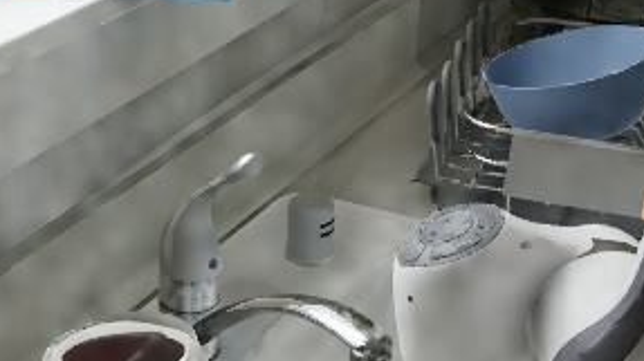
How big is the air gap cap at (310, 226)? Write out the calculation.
Real span ~ 6.3 cm
Endpoints: (310, 193), (310, 266)
Span in the image = 266 - 193 = 73 px
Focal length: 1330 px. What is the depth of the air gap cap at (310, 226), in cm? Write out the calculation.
Depth = focal length * real span / span in the image = 1330 * 6.3 / 73 = 114.8 cm
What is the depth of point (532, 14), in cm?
163.6
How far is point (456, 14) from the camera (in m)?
1.685
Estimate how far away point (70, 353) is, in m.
0.536
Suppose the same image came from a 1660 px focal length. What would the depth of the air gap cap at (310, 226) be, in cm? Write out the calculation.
Depth = focal length * real span / span in the image = 1660 * 6.3 / 73 = 143.3 cm
